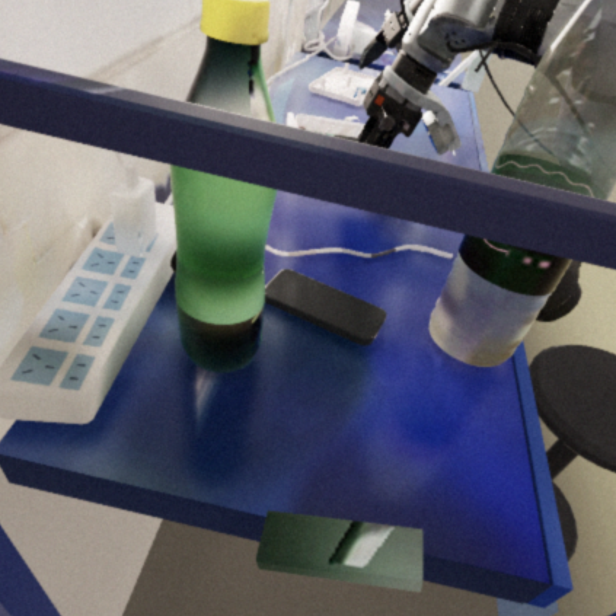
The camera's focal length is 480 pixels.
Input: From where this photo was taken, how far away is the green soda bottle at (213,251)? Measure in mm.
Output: The camera sees the green soda bottle at (213,251) at a depth of 291 millimeters.
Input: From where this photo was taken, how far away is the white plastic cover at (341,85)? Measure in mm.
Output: The camera sees the white plastic cover at (341,85) at a depth of 974 millimeters.
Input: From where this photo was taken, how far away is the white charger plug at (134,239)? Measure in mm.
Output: The camera sees the white charger plug at (134,239) at a depth of 399 millimeters.
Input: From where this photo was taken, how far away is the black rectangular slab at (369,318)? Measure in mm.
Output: The camera sees the black rectangular slab at (369,318) at a depth of 437 millimeters.
